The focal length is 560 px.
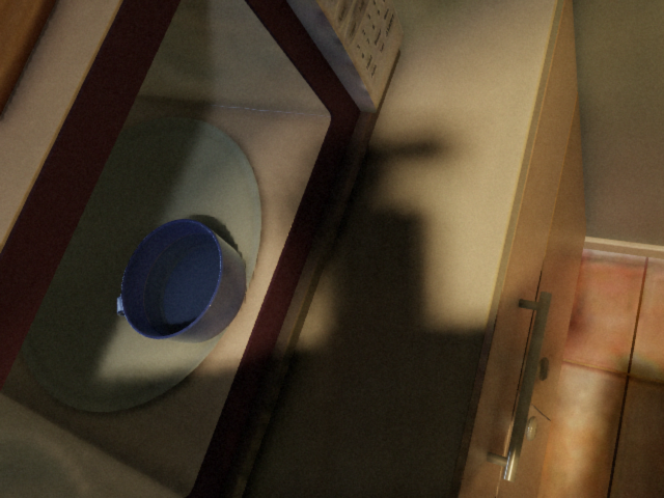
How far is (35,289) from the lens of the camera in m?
0.311

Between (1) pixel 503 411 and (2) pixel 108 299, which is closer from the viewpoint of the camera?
(2) pixel 108 299

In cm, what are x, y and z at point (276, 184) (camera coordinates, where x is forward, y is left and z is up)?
(54.5, 5.4, 6.3)

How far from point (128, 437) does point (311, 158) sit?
311 mm

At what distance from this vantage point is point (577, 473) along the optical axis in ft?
3.988

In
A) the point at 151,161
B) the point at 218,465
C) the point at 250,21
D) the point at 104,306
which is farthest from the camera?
the point at 151,161

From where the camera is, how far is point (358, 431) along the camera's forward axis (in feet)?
1.620

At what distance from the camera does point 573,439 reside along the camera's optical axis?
1240 millimetres

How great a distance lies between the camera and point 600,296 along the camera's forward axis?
1.315 metres

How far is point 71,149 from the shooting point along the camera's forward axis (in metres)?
0.312

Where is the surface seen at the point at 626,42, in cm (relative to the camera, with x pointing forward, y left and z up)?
(68.5, -35.9, 25.2)

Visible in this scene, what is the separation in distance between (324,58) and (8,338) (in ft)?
1.125

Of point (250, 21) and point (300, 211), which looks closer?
point (250, 21)

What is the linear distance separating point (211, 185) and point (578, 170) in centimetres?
65.2

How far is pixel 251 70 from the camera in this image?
0.510m

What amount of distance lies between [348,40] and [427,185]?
15.5 cm

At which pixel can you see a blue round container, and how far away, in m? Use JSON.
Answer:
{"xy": [202, 279], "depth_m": 0.501}

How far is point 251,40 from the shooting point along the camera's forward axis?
0.461m
